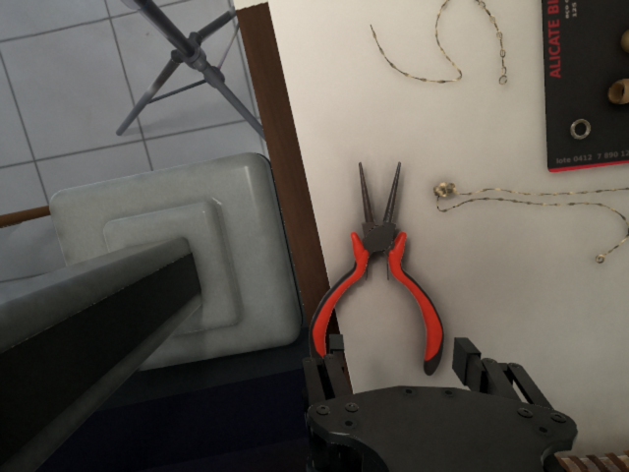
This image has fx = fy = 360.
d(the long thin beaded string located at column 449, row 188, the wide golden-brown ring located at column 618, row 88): 0.114 m.
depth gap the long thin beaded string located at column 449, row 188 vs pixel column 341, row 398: 0.094 m.
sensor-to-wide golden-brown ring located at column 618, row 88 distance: 0.216 m.
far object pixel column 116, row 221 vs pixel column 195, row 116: Pixel column 195, row 116.
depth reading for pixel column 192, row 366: 1.035 m.
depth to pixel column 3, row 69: 1.121 m.
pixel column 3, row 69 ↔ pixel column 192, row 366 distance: 1.083 m.
